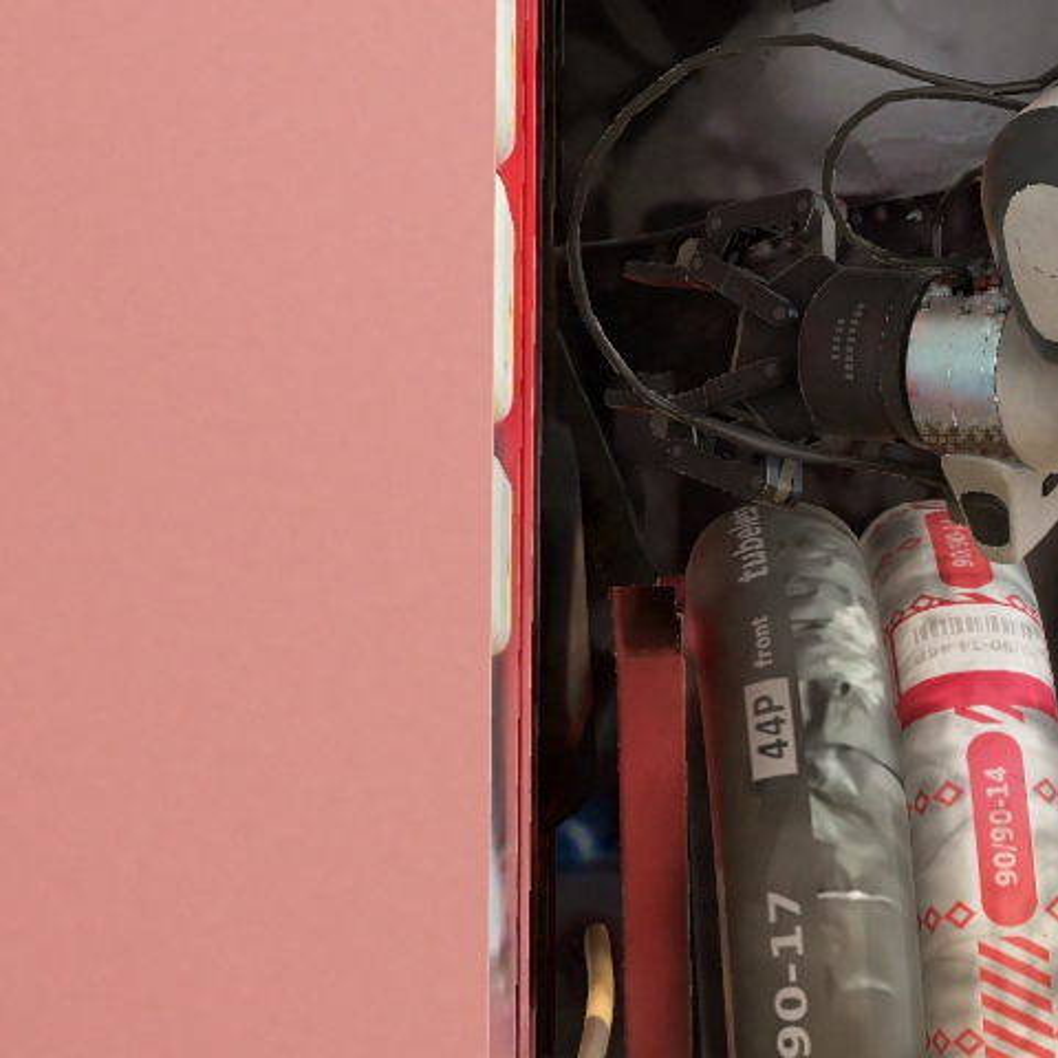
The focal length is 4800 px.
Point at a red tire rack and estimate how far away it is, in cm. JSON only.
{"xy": [646, 640], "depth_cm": 237.1}
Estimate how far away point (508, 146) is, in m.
1.955
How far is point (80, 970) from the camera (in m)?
1.586
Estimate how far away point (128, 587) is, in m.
1.595
